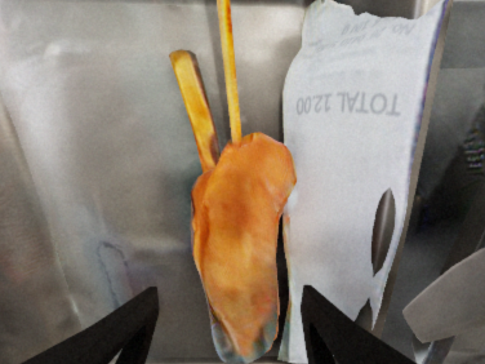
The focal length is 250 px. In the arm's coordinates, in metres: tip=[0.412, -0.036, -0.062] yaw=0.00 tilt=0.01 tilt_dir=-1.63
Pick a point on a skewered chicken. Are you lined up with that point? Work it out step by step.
Skewered chicken: pixel (254, 200)
Where the gripper would land: (233, 263)
Error right in the picture ≈ 0.009 m
Error up in the picture ≈ 0.037 m
Picture right, in the arm's axes = (cos(yaw), sin(yaw)) = (cos(0.00), sin(0.00)) = (1.000, 0.000)
Picture up, in the arm's axes = (-sin(yaw), cos(yaw)) = (0.000, 1.000)
Move = error right × picture right + error up × picture up = 0.009 × (1.000, 0.000) + 0.037 × (0.000, 1.000) = (0.009, 0.037) m
New position = tip + move = (0.412, -0.036) + (0.009, 0.037) = (0.421, 0.001) m
Distance to move = √(0.009² + 0.037²) = 0.038 m
Lined up (within 0.02 m)? 0.038 ≥ 0.02, so no
